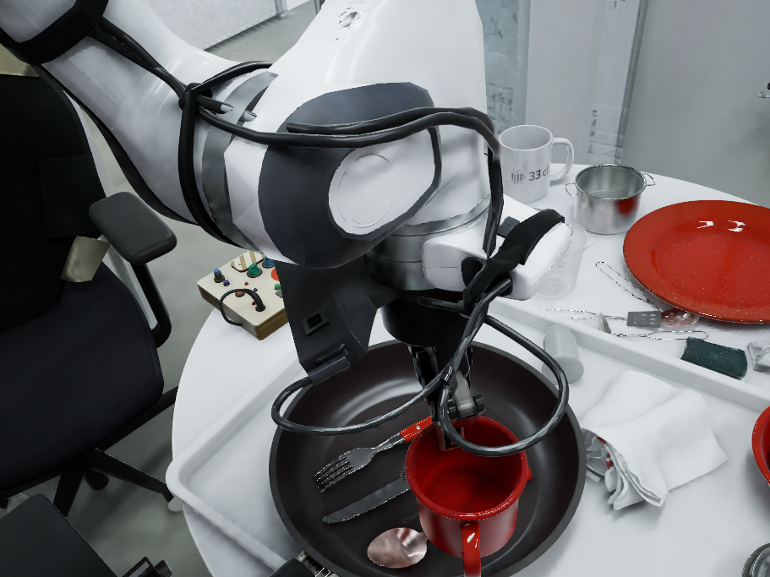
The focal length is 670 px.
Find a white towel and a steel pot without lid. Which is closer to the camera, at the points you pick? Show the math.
White towel: pixel (654, 447), depth ~ 64.5 cm
Steel pot without lid: pixel (618, 203), depth ~ 93.9 cm
Compare the depths: 64.5 < 93.9
Closer: white towel
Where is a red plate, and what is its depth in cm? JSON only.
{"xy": [669, 247], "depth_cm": 93.9}
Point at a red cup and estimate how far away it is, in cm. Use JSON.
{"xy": [480, 504], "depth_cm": 56.7}
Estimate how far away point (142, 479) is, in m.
1.54
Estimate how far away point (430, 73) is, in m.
0.34
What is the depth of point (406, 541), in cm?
65.1
